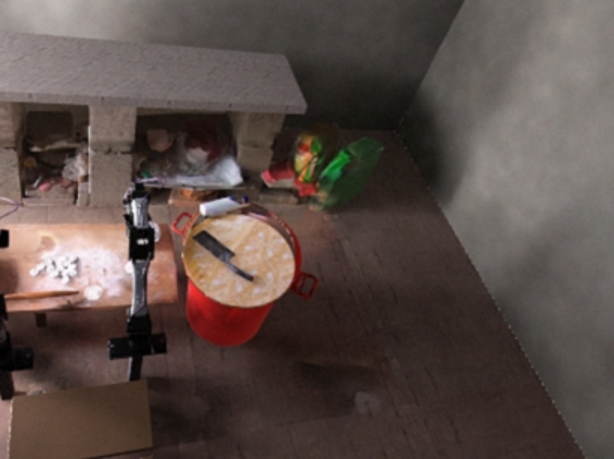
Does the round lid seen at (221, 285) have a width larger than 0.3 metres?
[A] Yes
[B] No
[A] Yes
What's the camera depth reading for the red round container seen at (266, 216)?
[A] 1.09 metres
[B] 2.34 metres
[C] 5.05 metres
[B] 2.34 metres
